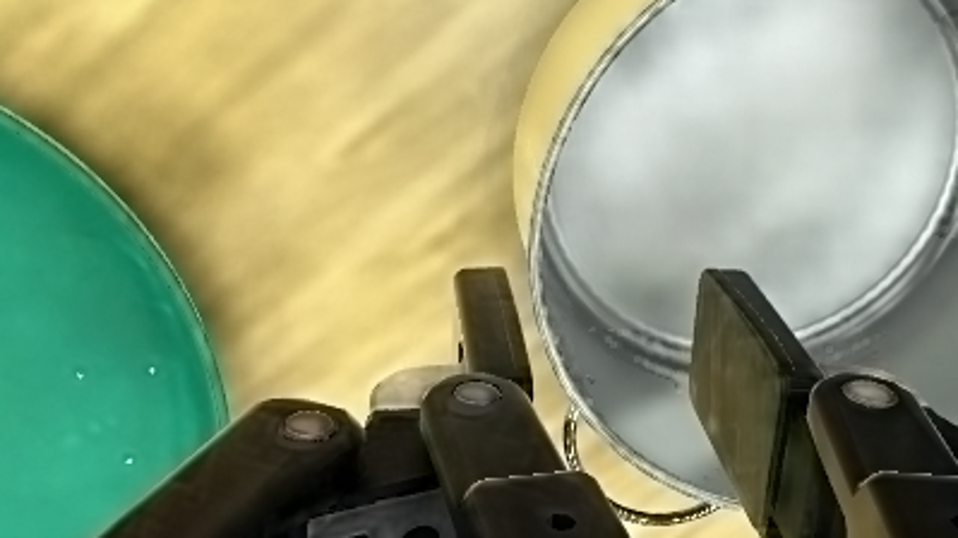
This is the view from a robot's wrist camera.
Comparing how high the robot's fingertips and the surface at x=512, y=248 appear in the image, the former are lower.
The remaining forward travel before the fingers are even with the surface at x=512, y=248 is 9.8 cm.
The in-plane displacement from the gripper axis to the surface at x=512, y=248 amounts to 0.3 cm to the left and 2.6 cm down.
